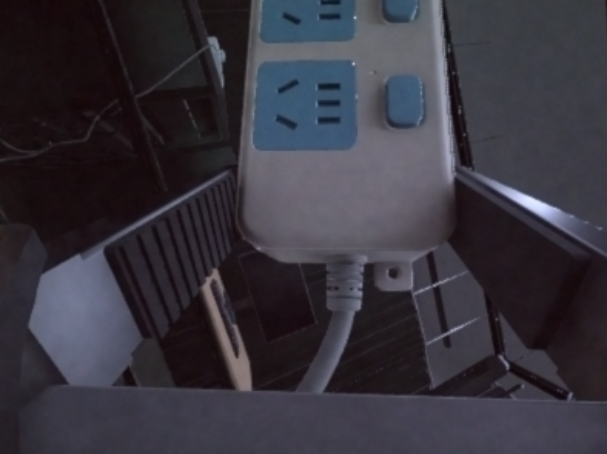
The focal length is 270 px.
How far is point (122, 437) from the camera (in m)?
0.02
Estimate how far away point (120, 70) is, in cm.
80.6
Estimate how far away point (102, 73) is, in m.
0.92
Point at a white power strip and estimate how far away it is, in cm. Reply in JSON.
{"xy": [367, 166], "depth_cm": 8.5}
